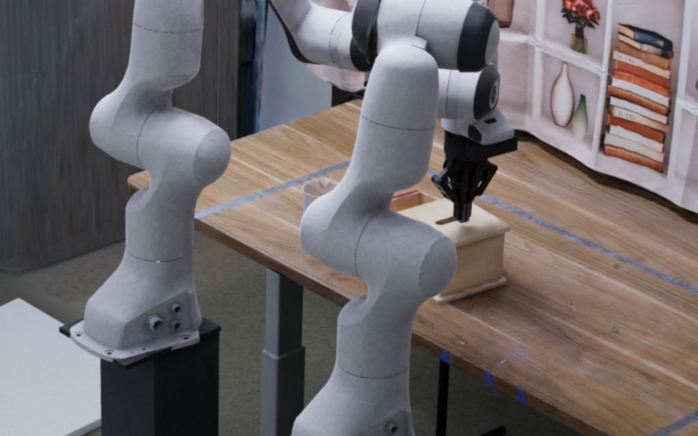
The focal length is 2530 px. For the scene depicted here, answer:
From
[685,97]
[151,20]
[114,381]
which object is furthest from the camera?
[685,97]

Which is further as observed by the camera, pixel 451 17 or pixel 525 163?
pixel 525 163

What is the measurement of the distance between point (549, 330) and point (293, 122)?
93.6 cm

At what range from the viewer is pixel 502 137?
162.93 inches

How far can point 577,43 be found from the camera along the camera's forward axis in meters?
4.688

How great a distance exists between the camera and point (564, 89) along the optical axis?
474.9 centimetres

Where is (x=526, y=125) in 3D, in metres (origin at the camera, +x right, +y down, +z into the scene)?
(0.341, -0.179, 4.858)

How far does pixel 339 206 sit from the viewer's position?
3.680 m

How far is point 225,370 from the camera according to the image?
19.069 ft

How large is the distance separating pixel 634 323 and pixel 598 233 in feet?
1.122

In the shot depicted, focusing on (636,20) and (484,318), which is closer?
(484,318)

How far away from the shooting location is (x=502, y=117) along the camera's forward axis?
4165 millimetres

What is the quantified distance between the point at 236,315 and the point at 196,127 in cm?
212.3

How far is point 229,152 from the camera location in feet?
13.084

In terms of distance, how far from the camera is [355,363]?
3751 mm

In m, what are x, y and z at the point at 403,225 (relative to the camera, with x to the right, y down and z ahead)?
(0.078, 0.011, 3.659)

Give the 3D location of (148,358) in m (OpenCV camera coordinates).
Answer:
(-0.323, 0.226, 4.070)

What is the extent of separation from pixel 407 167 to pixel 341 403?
384mm

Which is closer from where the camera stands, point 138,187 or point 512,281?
point 512,281

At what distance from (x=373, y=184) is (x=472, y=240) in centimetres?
64.0

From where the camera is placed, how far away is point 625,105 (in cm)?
463.1

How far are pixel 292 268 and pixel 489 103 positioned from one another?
1.728ft

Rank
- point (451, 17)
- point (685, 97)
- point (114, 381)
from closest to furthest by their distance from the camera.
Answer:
1. point (451, 17)
2. point (114, 381)
3. point (685, 97)
